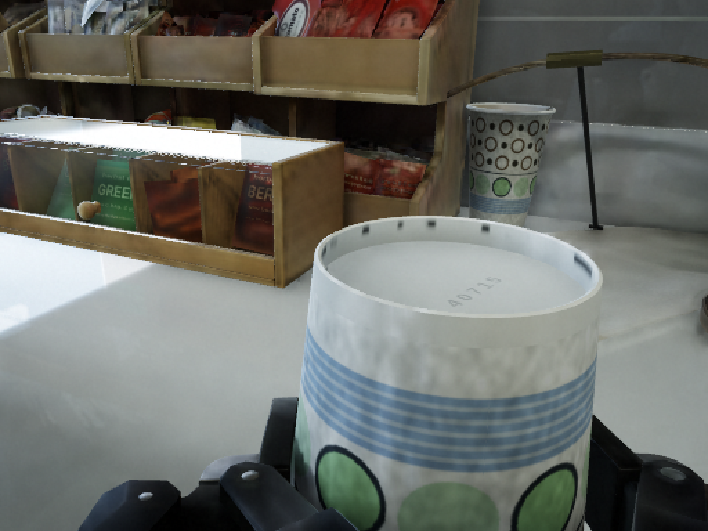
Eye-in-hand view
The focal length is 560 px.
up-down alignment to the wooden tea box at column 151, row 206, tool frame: 1.4 inches up.
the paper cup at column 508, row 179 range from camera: 21.8 inches.
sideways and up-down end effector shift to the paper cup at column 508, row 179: 6.2 inches to the right, 2.0 inches up.
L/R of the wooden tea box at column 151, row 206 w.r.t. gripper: Left.
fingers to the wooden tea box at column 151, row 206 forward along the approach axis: 12.0 inches.
